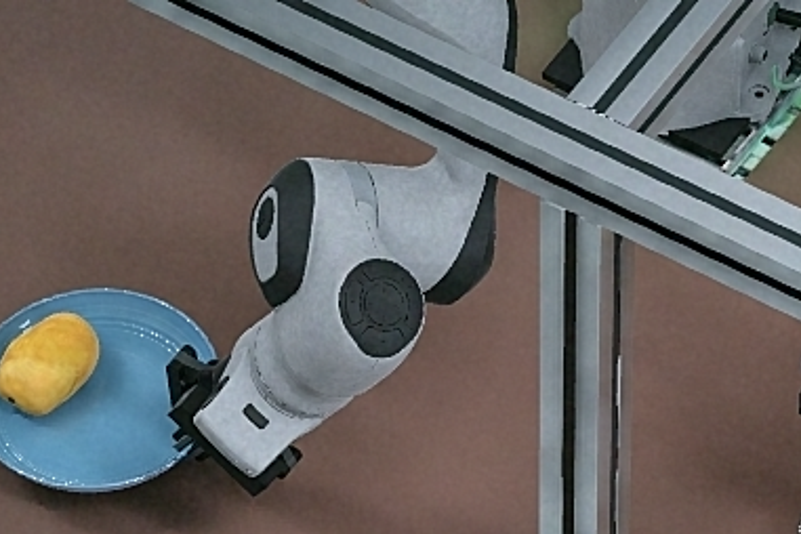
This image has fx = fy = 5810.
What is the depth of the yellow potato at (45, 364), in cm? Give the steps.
Physical size ≈ 8.7 cm
Edges: (9, 401), (87, 323)
Apparent size = √((87 − 9)² + (401 − 323)²) = 110 px
Distance from the camera = focal length × physical size ÷ apparent size = 5810 × 8.7 ÷ 110 = 459.5 cm
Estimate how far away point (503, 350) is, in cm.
461.4
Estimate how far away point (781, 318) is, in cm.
463.5
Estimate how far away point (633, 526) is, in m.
4.507
